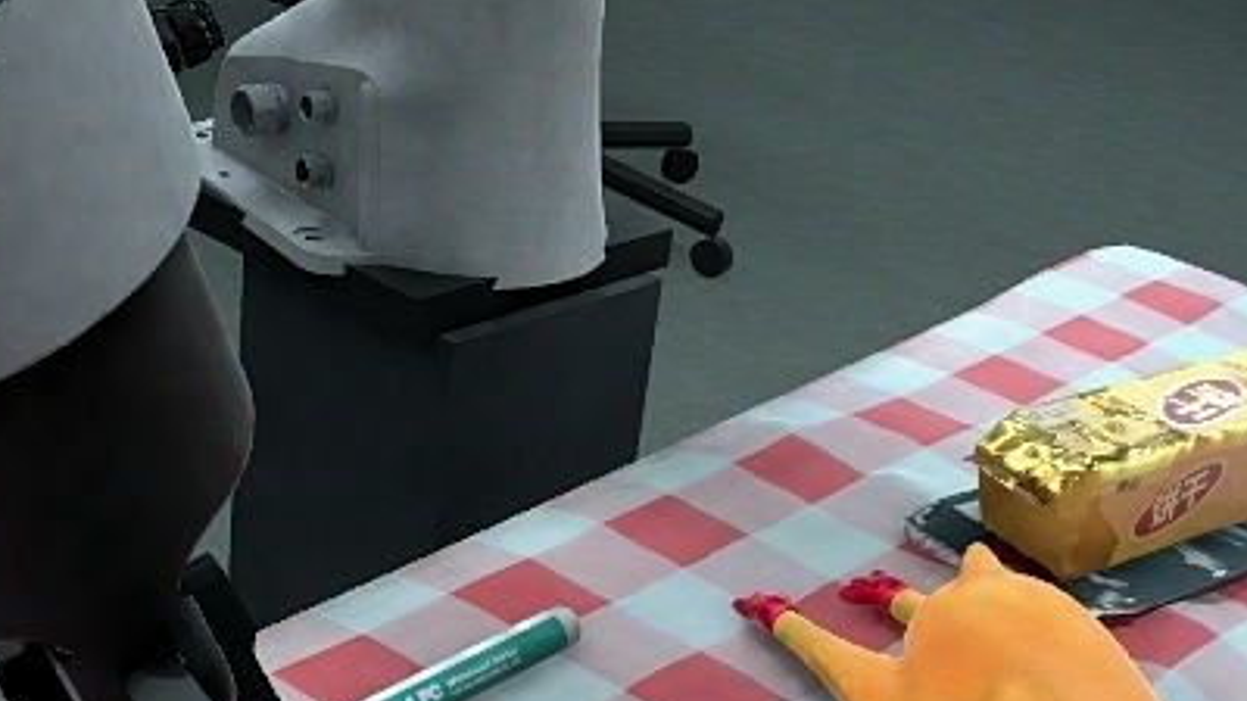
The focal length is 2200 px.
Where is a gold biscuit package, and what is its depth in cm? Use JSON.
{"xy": [1208, 475], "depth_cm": 86.0}
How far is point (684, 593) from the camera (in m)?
0.80
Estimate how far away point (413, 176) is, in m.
0.96
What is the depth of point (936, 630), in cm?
70.4
